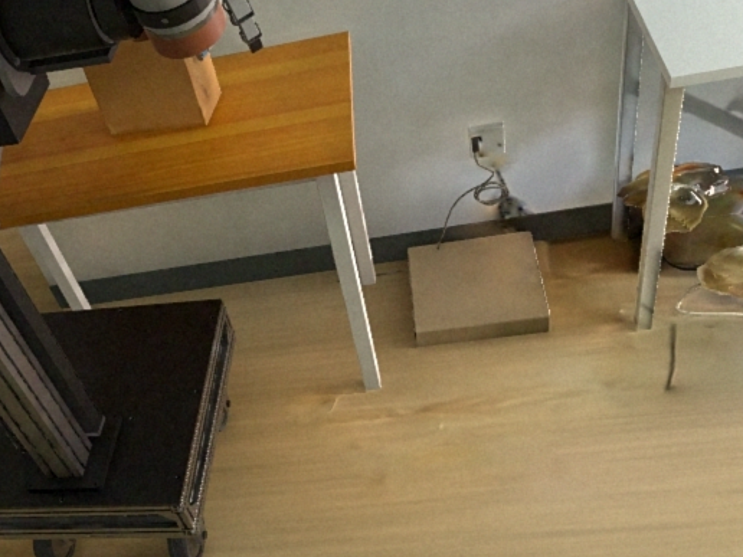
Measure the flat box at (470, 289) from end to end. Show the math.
Real span ≈ 34.2 cm
Edges: (411, 297), (542, 281)
Span in pixels = √((542 − 411)² + (297 − 281)²) = 132 px
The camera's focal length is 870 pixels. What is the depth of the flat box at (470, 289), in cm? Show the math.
Distance = focal length × real span ÷ span in pixels = 870 × 34.2 ÷ 132 = 225.4 cm
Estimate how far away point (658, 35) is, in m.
1.715
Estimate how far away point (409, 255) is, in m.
2.451
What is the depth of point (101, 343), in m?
2.049
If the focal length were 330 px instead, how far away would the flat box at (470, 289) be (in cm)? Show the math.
Distance = focal length × real span ÷ span in pixels = 330 × 34.2 ÷ 132 = 85.5 cm
